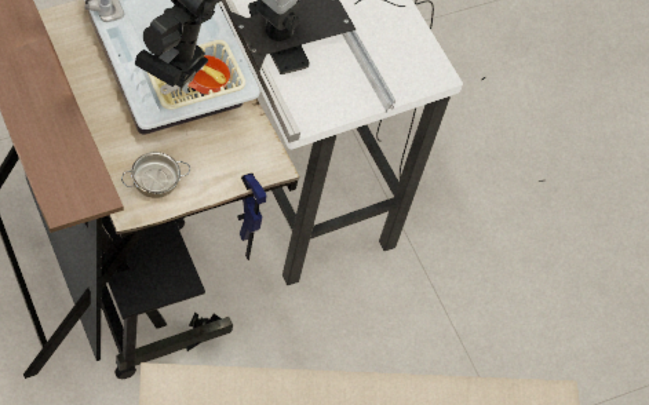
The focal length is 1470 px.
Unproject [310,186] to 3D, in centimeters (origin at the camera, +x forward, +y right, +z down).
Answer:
(337.1, -3.1, -3.6)

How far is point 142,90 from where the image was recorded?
300.6 centimetres

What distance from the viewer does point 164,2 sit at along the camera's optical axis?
3228 millimetres

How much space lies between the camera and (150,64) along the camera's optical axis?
9.250ft

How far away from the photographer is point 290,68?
10.467 feet

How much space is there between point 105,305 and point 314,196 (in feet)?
1.958

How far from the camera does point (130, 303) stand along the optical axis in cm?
329.1

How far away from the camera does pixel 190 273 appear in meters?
3.351

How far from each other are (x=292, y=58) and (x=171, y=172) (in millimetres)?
391

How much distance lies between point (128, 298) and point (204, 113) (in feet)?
1.619

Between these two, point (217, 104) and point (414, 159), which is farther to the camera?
point (414, 159)

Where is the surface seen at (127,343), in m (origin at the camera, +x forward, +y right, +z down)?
(3.421, -0.459, 0.330)

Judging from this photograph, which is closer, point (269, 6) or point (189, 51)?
point (189, 51)

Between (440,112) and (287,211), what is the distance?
0.506 metres

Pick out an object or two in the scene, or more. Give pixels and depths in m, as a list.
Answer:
- yellow dish rack (164, 102): 3.013 m
- silver metal pot (160, 178): 3.024 m

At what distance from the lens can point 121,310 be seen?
10.761 feet

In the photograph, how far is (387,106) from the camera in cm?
318.4

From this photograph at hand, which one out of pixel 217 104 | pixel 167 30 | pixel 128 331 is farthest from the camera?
pixel 128 331
